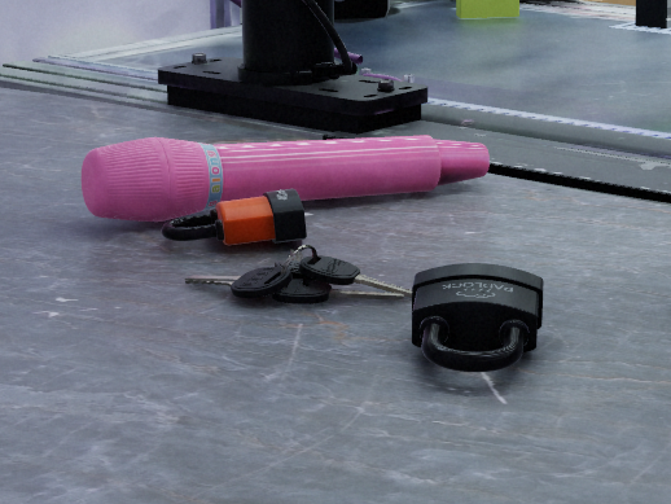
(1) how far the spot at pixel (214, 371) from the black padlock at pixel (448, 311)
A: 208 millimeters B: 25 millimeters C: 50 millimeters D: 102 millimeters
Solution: D: 102 millimeters
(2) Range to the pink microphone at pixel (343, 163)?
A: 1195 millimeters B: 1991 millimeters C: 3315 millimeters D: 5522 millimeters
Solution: A: 1195 millimeters
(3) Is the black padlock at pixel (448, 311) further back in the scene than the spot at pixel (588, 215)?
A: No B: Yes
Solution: A: No
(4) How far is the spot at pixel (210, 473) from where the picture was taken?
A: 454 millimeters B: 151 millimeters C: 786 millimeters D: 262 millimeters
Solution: C: 786 millimeters
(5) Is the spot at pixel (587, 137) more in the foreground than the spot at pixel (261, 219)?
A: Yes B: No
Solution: B: No
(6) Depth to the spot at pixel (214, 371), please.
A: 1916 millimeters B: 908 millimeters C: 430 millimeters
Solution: B: 908 millimeters
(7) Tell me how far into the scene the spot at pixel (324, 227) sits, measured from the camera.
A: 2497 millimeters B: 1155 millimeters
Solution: B: 1155 millimeters
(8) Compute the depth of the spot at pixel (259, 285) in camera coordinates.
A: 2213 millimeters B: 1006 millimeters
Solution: B: 1006 millimeters
